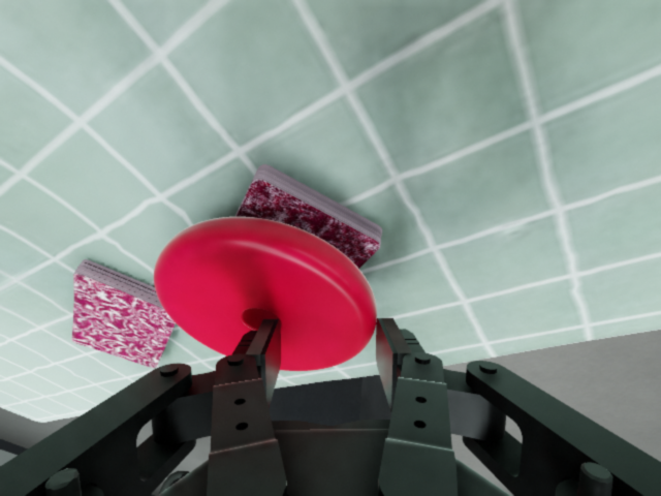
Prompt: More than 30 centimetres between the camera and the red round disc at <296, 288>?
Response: no

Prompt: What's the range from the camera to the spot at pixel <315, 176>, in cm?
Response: Its depth is about 13.7 centimetres.

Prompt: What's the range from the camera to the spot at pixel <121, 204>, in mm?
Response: Roughly 161 millimetres from the viewpoint.

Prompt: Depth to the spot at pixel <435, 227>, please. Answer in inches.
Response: The spot at pixel <435, 227> sits about 5.8 inches away.

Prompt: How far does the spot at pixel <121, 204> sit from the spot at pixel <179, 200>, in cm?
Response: Close to 3.0 centimetres.

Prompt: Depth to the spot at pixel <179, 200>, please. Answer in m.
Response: I'd estimate 0.155 metres.

